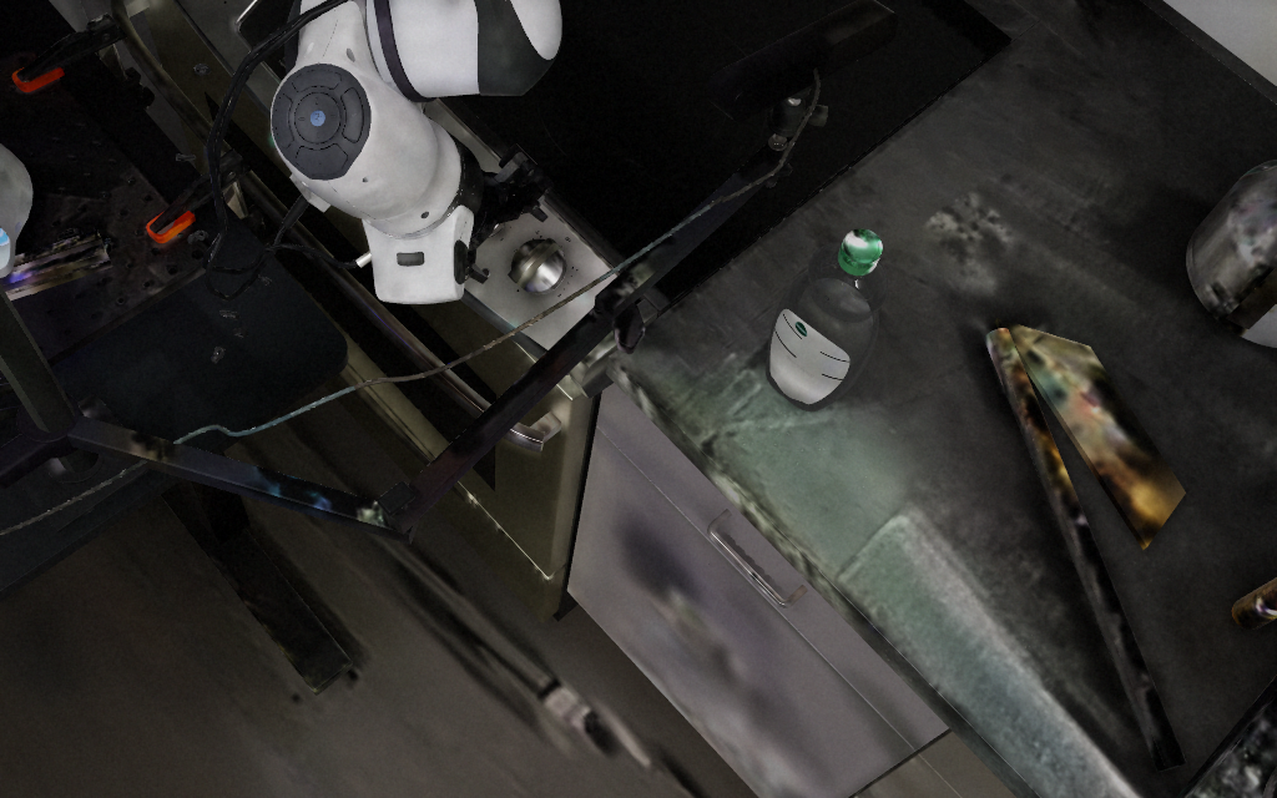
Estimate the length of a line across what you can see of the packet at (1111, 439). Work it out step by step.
Actual size ≈ 20.7 cm
Opposite edges: (1039, 330), (1165, 522)
Apparent size = sqrt((1165 - 1039)^2 + (522 - 330)^2) = 230 px
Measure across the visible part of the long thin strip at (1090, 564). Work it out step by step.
Actual size ≈ 40.4 cm
Opposite edges: (996, 329), (1172, 767)
Apparent size = sqrt((1172 - 996)^2 + (767 - 329)^2) = 472 px
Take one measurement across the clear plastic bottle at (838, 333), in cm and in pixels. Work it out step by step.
Actual size ≈ 8.7 cm
Opposite edges: (779, 304), (872, 351)
Apparent size = sqrt((872 - 779)^2 + (351 - 304)^2) = 104 px
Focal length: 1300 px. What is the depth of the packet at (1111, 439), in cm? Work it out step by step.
Depth = focal length * actual size / apparent size = 1300 * 20.7 / 230 = 117.0 cm
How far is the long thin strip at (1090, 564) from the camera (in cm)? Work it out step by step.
Depth = focal length * actual size / apparent size = 1300 * 40.4 / 472 = 111.3 cm
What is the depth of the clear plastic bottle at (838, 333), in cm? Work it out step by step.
Depth = focal length * actual size / apparent size = 1300 * 8.7 / 104 = 108.7 cm
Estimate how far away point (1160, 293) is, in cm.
126.8
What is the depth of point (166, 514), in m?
2.015
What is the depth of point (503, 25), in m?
0.830
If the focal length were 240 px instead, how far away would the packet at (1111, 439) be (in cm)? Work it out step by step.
Depth = focal length * actual size / apparent size = 240 * 20.7 / 230 = 21.6 cm
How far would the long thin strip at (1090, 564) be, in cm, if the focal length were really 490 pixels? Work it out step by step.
Depth = focal length * actual size / apparent size = 490 * 40.4 / 472 = 41.9 cm
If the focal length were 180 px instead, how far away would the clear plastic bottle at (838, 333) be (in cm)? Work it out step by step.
Depth = focal length * actual size / apparent size = 180 * 8.7 / 104 = 15.1 cm
